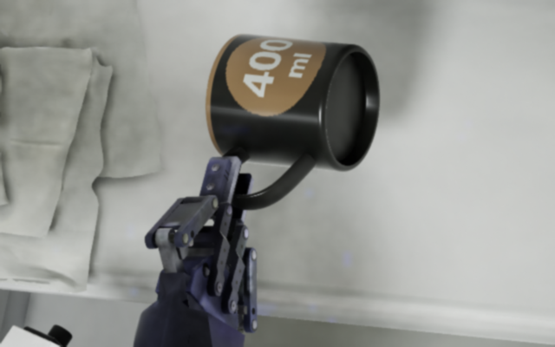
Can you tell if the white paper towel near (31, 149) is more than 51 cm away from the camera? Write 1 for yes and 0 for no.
1
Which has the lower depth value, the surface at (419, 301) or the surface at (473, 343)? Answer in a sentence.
The closer one is the surface at (419, 301).
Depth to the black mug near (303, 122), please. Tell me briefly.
Depth: 108.4 cm.
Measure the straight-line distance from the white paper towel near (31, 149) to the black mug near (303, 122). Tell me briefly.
Close to 24.0 cm.
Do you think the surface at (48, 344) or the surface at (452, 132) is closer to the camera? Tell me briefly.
The surface at (48, 344), by the look of it.
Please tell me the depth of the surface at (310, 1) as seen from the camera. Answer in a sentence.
The surface at (310, 1) sits about 129.9 cm away.
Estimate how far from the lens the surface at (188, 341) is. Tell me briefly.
102.1 cm or so.
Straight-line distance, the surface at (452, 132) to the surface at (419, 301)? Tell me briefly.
14.3 cm
